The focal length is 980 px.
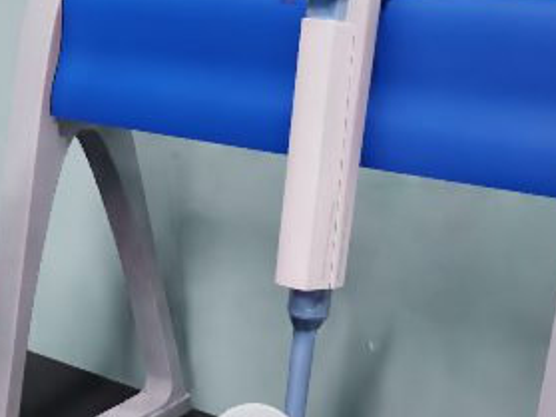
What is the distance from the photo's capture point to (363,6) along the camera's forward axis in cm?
36.6

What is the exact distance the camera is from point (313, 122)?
0.366 meters

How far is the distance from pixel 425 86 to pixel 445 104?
0.43 inches

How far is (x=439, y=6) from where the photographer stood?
14.70 inches

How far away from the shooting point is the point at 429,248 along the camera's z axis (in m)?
0.506

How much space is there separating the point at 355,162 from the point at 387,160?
0.041ft

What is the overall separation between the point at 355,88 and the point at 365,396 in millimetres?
236

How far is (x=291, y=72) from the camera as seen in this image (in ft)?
1.340

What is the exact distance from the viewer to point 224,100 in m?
0.424

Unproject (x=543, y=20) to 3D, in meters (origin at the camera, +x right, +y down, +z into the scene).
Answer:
(0.092, -0.065, 0.351)

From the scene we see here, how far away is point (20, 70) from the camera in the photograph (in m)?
0.480

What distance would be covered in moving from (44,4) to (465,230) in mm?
233

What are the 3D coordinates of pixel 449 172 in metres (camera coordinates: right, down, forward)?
(0.064, -0.013, 0.370)

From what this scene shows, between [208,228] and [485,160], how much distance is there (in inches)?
10.08

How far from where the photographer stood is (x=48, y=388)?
649mm

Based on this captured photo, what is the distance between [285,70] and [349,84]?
1.90 inches

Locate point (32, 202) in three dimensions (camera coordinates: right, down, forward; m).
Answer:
(-0.120, -0.003, 0.477)

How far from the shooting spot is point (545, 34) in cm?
35.0
